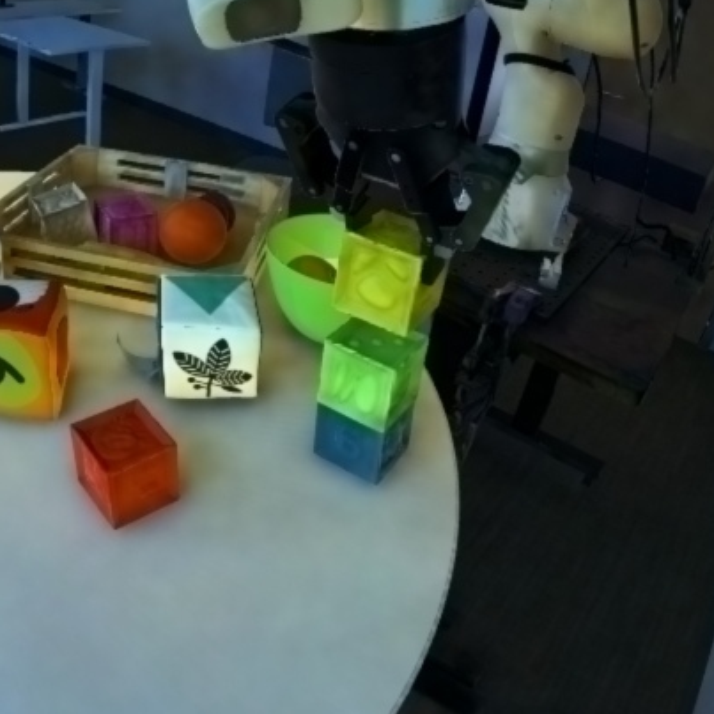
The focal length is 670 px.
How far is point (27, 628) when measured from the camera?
0.339m

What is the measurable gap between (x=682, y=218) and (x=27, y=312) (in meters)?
1.250

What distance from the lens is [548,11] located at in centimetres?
72.3

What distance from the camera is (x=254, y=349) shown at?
19.65 inches

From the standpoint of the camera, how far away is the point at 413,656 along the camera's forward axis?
0.372m

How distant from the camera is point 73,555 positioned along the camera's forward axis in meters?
0.389

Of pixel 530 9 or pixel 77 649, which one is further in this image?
pixel 530 9

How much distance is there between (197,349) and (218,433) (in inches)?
2.63

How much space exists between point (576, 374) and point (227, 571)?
1.616 ft

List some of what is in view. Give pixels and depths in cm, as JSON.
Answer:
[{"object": "round orange toy", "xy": [199, 236], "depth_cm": 65.9}, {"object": "multicoloured patterned cube", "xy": [9, 376], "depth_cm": 44.7}, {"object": "yellow cube", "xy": [372, 254], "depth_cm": 39.4}, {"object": "green triangle cube", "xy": [211, 328], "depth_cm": 48.3}]

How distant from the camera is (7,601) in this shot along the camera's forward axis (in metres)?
0.349

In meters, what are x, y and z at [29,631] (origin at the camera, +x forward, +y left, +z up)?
(0.337, 0.190, -0.163)

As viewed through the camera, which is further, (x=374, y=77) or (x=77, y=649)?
(x=77, y=649)

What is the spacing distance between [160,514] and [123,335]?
21.3 cm

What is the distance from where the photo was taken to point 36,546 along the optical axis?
387mm

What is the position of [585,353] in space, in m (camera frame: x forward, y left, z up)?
(0.759, -0.269, 0.001)

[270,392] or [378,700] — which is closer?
[378,700]

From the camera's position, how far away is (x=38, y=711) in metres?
0.299
